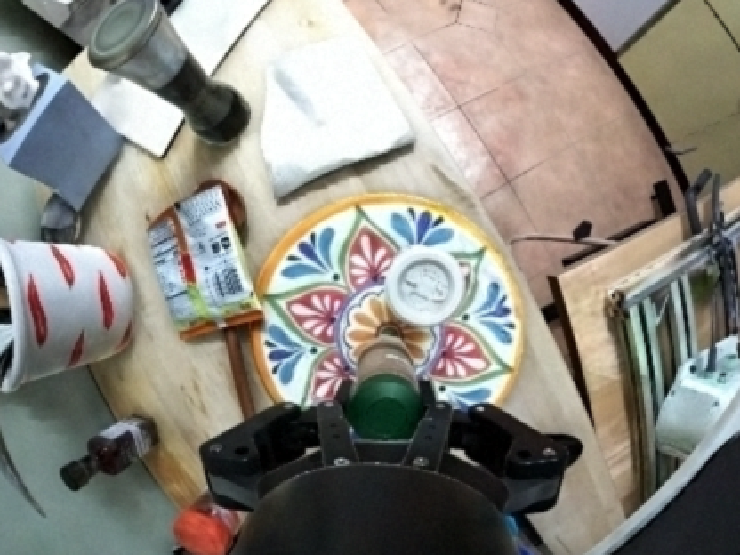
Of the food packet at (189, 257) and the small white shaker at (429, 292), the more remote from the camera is the food packet.
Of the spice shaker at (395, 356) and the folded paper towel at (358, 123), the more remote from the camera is the folded paper towel.
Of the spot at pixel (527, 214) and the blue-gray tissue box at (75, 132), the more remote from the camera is the spot at pixel (527, 214).
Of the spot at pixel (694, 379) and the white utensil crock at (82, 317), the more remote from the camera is the spot at pixel (694, 379).
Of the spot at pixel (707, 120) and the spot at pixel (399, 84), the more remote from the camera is the spot at pixel (707, 120).
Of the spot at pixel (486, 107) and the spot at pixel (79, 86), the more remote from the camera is the spot at pixel (486, 107).
